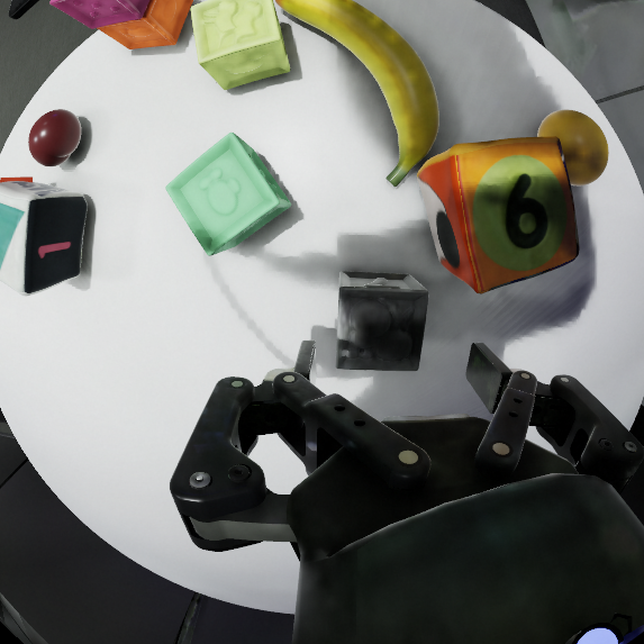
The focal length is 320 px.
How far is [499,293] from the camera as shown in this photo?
0.233 metres

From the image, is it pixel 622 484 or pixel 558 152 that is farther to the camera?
pixel 558 152

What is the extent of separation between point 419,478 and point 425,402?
21.9 cm

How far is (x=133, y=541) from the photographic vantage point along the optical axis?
1.348 ft

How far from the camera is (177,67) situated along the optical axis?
180mm

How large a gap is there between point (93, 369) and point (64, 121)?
0.246m

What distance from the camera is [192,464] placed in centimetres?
7.1

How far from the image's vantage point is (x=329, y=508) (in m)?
0.064

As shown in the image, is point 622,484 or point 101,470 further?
point 101,470

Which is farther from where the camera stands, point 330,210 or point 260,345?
point 260,345

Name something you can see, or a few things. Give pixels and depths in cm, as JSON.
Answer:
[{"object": "pink cube", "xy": [116, 7], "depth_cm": 10.2}, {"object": "white black cube", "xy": [44, 221], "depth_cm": 16.9}, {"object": "yellow banana", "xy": [328, 14], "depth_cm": 14.1}, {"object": "light green cube", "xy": [224, 30], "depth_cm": 13.0}, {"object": "grey cube", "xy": [373, 313], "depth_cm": 18.7}, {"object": "orange cube", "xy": [157, 25], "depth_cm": 13.8}]

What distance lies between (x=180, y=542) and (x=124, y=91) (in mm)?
586

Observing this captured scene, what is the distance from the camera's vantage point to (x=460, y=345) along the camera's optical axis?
9.85 inches

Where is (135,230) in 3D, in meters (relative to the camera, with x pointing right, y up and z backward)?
(-0.158, 0.074, -0.229)

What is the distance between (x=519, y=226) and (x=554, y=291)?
5.46 inches

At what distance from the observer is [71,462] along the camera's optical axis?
34.7cm

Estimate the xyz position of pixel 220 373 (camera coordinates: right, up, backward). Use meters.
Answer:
(-0.089, -0.046, -0.269)

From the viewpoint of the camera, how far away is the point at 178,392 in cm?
28.0
